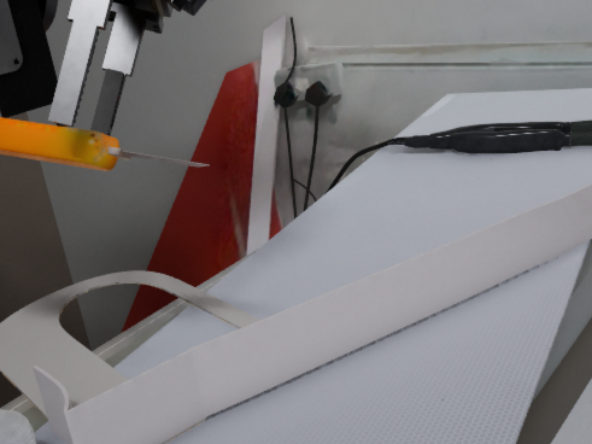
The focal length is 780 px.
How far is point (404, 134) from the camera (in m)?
1.088
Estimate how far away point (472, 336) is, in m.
0.559
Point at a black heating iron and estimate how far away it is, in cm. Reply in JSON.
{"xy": [540, 136], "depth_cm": 92.7}
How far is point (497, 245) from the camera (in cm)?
61.3
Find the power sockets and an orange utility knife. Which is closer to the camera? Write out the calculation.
Power sockets: pixel (317, 85), depth ≈ 151.6 cm
Orange utility knife: pixel (74, 140), depth ≈ 44.3 cm
Comparison: 44.3 < 151.6
Answer: orange utility knife
